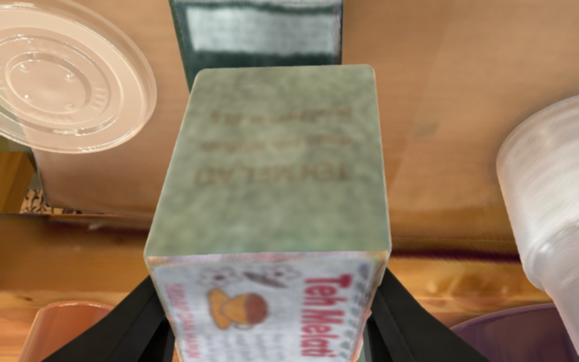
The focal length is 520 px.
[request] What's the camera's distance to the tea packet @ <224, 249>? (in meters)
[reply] 0.107 meters
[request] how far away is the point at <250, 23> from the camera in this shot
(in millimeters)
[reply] 150 millimeters
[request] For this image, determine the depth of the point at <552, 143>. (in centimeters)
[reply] 24.5 centimeters
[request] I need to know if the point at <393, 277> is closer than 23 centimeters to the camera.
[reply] yes
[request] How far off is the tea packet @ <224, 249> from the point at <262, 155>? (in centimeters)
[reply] 2.6 centimeters
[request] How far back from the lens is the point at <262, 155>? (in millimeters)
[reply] 122 millimeters
